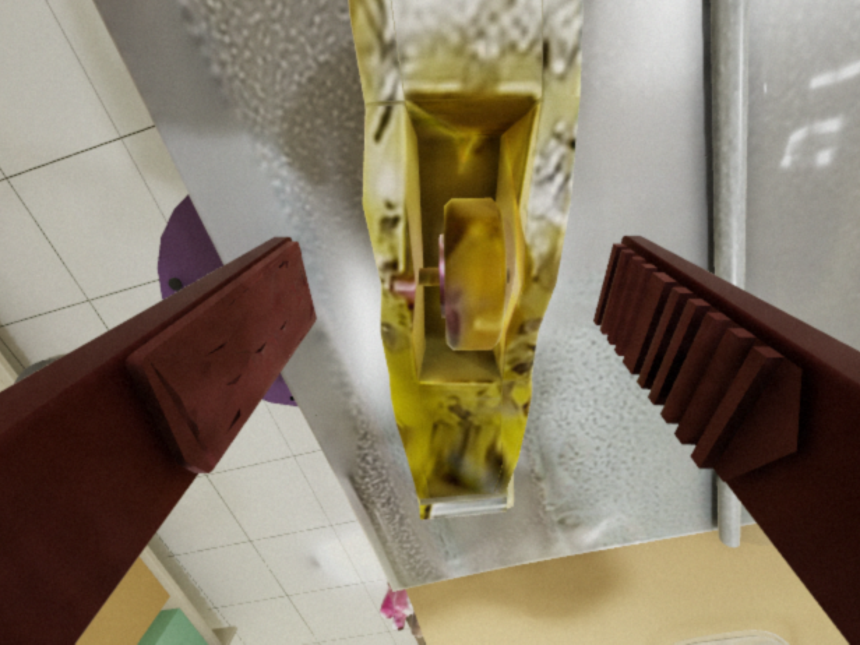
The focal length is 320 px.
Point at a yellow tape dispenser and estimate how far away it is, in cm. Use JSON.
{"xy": [503, 60], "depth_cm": 6.8}
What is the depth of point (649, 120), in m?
0.124
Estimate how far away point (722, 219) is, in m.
0.128
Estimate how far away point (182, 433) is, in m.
0.042
